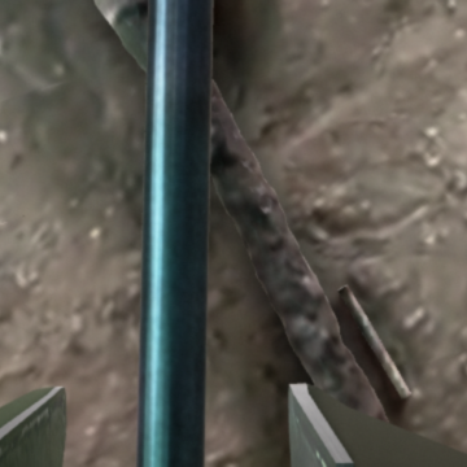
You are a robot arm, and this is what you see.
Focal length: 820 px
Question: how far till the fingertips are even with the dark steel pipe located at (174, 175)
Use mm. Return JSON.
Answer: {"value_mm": 33}

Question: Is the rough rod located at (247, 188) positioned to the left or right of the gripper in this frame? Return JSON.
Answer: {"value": "right"}

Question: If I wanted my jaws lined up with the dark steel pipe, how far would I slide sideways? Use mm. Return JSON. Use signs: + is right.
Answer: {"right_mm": -3}

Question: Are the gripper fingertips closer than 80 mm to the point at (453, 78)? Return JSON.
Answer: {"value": false}

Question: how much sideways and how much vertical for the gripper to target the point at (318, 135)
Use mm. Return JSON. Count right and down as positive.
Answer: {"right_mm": 41, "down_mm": -79}

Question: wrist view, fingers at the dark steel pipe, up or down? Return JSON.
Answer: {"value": "up"}

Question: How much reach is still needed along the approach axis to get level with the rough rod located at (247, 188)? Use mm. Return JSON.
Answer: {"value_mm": 55}

